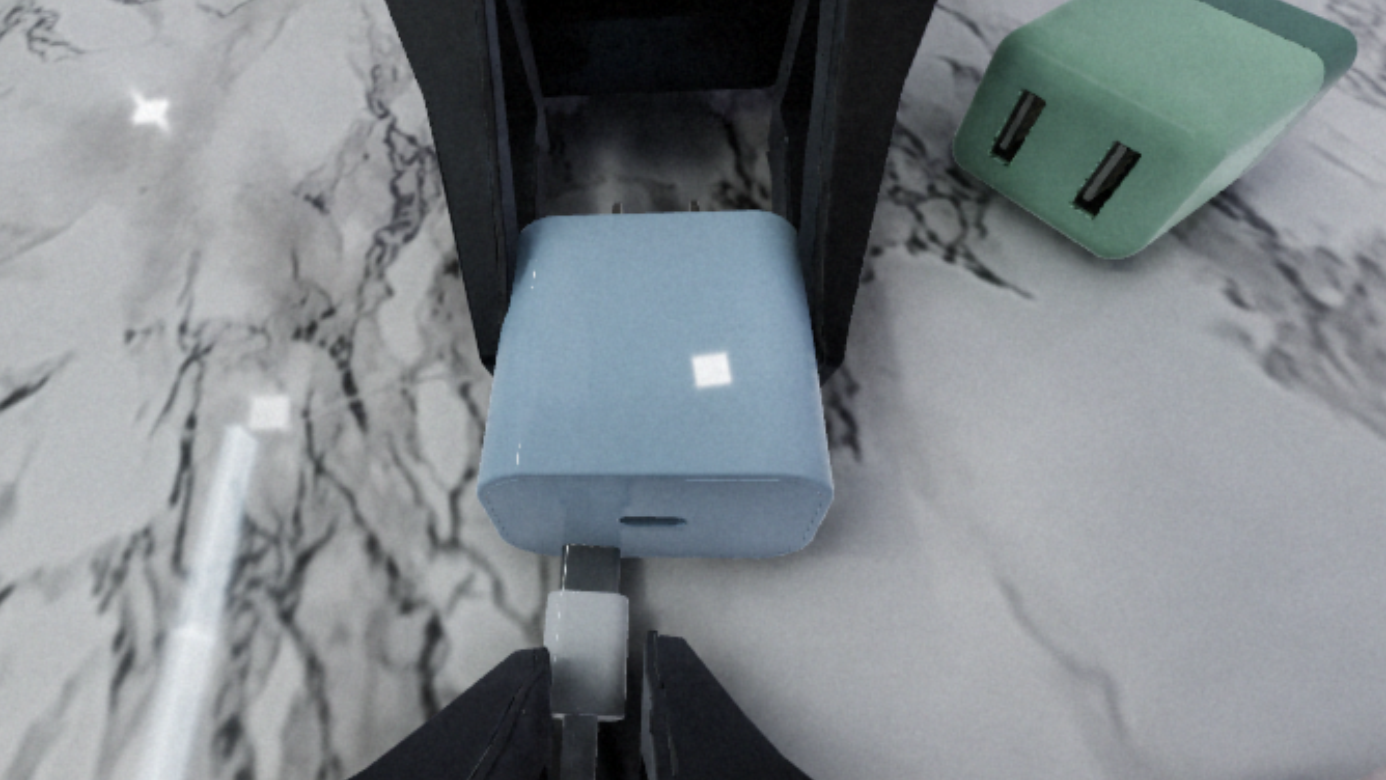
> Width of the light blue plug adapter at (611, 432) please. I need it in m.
About 0.040 metres.
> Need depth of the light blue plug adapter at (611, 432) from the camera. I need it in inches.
2.9 inches, roughly.
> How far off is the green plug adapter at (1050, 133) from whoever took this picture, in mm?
Approximately 114 millimetres.
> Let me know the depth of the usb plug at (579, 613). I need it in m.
Approximately 0.084 metres.
